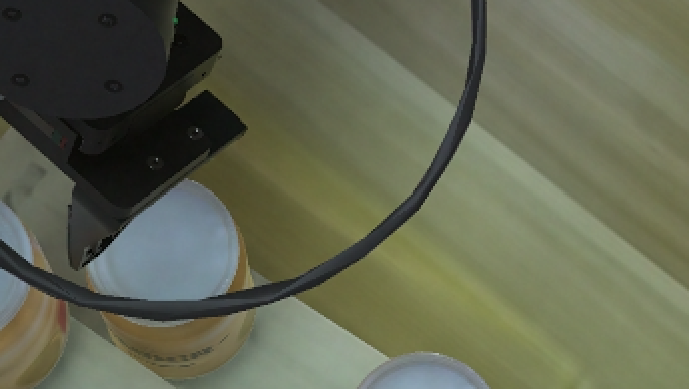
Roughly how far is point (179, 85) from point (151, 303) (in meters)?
0.09

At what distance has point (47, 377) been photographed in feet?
3.09

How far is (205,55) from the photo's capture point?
78.1cm

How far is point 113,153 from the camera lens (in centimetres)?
77.1

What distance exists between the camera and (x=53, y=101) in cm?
67.1

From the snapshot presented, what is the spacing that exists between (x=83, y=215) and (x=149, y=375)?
0.17m

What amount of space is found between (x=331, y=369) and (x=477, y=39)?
30.5 centimetres

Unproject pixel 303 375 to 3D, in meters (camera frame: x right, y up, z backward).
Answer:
(-0.017, -0.076, -1.002)

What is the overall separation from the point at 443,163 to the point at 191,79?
104 millimetres

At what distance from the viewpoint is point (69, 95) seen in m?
0.67

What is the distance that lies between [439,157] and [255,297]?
0.07 m

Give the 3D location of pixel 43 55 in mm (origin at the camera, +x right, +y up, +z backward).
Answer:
(-83, 38, -657)

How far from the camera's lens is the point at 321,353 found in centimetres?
100.5

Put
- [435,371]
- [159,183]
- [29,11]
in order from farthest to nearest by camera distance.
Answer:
[435,371]
[159,183]
[29,11]

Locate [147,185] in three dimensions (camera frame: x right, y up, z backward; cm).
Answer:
(-6.4, 0.3, -76.7)

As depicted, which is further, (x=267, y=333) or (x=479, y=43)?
(x=267, y=333)

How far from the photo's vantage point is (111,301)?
720 mm

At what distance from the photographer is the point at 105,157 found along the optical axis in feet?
2.52

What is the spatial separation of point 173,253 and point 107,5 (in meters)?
0.29

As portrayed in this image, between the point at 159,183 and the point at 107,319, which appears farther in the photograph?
the point at 107,319

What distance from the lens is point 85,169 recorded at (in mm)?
763

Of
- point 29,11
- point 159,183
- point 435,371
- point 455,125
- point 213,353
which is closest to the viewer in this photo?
point 29,11

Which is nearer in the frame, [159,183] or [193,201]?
[159,183]
